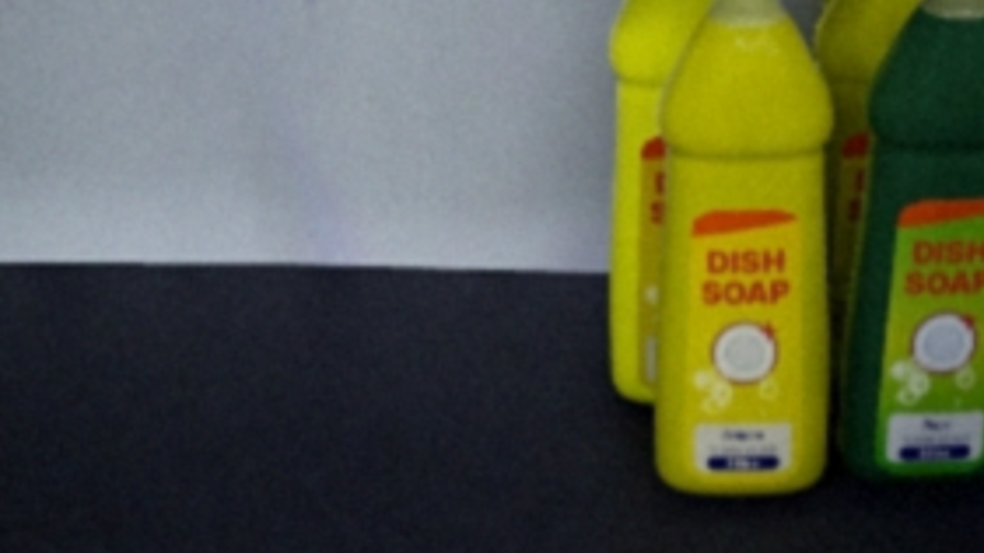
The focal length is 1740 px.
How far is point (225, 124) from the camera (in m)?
1.017
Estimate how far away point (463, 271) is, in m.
1.052
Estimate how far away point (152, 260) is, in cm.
106.7
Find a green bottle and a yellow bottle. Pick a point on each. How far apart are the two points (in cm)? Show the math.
Green bottle: pixel (950, 75), depth ≈ 73.7 cm
Yellow bottle: pixel (730, 344), depth ≈ 79.7 cm
Gap across the image ≈ 14.5 cm
Depth gap = 79.7 - 73.7 = 6.0 cm
Total distance = √(gap across the image² + depth gap²) = √(14.5² + 6.0²) = 15.7 cm
